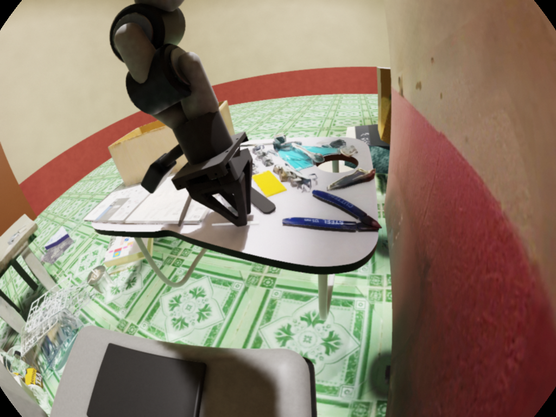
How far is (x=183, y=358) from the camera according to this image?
261 millimetres

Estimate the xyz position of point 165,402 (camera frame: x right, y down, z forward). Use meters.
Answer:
(-0.148, 0.257, 0.197)

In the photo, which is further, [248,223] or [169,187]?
[169,187]

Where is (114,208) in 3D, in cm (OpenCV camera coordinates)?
(-37.1, -0.1, 42.4)

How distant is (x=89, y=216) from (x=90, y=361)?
1.074 feet

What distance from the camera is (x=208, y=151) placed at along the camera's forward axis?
22.1 cm

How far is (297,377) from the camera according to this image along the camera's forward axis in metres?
0.23

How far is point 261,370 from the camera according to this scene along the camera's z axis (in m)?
0.24

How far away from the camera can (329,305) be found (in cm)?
49.4

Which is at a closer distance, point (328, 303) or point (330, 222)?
point (330, 222)

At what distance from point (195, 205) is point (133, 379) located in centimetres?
30.6

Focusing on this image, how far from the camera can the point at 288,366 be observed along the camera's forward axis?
24.4 cm

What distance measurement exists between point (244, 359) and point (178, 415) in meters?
0.12

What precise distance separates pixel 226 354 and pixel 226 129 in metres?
0.29

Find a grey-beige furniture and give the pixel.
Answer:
[42, 275]

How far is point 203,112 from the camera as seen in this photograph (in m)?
0.20

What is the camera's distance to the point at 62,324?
1.326 ft

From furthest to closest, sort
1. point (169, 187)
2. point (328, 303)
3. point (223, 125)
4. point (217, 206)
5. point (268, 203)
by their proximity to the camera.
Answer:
1. point (328, 303)
2. point (169, 187)
3. point (268, 203)
4. point (217, 206)
5. point (223, 125)
